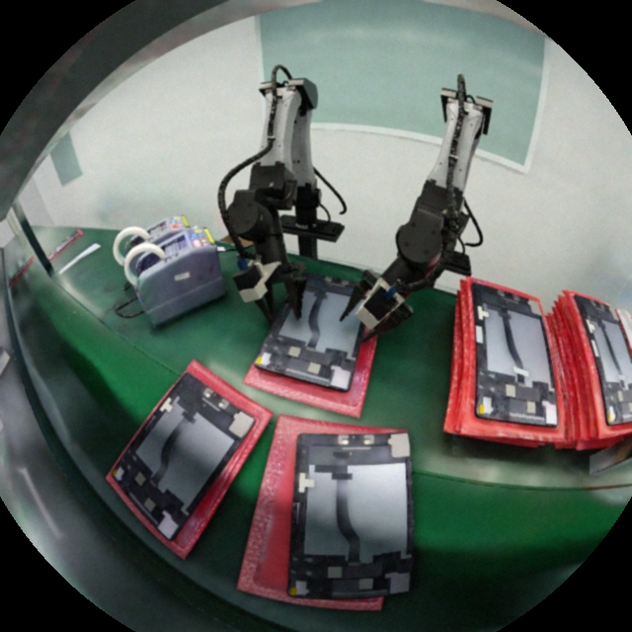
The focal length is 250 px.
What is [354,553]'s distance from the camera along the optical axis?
0.217 meters

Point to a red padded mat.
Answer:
(197,528)

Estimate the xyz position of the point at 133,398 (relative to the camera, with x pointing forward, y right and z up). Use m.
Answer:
(0.375, -0.350, -0.158)

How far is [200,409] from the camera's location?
35.6 centimetres

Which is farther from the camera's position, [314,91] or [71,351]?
[71,351]

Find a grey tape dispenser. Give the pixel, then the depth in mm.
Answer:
(156, 287), 418 mm

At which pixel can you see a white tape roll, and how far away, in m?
(134,231), 0.464 m

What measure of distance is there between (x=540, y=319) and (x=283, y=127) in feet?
1.936

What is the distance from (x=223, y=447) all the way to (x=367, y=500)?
0.218m

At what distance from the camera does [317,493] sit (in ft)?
0.909

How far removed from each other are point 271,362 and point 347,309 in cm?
15.4

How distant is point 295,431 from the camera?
0.340m

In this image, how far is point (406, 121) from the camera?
90.1cm

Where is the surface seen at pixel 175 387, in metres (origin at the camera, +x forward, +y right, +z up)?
(0.381, -0.247, -0.126)

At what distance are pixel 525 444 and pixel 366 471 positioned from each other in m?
0.269

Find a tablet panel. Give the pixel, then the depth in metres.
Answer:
[170,445], 0.311 metres

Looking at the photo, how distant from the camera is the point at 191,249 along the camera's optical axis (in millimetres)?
420

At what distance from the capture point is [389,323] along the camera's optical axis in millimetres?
381

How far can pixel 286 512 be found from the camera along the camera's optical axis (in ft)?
0.863

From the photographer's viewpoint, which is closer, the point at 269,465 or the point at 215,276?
the point at 269,465

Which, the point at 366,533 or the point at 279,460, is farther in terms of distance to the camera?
the point at 279,460
